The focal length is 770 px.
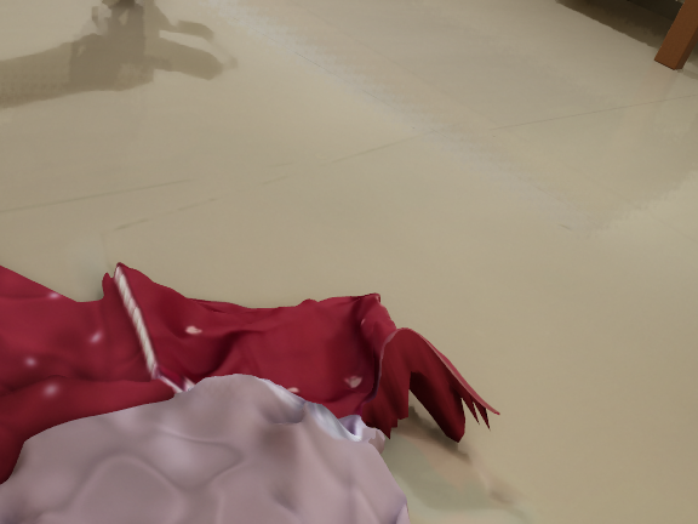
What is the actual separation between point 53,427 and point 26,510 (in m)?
0.052

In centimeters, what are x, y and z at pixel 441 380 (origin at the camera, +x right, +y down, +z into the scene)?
(6.1, 7.8, 50.9)

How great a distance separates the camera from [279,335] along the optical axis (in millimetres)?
541

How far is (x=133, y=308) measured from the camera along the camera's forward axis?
20.15 inches

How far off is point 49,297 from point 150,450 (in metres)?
0.171

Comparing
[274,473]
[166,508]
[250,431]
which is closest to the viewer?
[166,508]

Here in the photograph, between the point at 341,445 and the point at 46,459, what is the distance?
154mm

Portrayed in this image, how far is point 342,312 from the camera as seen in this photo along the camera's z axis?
584mm

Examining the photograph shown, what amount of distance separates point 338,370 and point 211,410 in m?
0.124

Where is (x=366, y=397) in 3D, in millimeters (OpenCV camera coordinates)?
(12, 89, 507)

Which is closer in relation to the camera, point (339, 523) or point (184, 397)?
point (339, 523)

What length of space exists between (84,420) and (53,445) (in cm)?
2.4

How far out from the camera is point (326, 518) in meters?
0.400

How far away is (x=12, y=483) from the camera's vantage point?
14.82 inches

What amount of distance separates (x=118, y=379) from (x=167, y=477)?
0.103 meters

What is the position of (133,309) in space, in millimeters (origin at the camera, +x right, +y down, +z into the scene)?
(-143, 32, 511)

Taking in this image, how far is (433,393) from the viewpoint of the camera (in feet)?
1.688

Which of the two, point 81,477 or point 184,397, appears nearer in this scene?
point 81,477

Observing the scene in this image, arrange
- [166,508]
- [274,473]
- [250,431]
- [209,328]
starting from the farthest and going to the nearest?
[209,328], [250,431], [274,473], [166,508]

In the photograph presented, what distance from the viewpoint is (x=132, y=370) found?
484mm

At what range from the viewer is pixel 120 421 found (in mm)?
427

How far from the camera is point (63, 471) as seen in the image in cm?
38.6
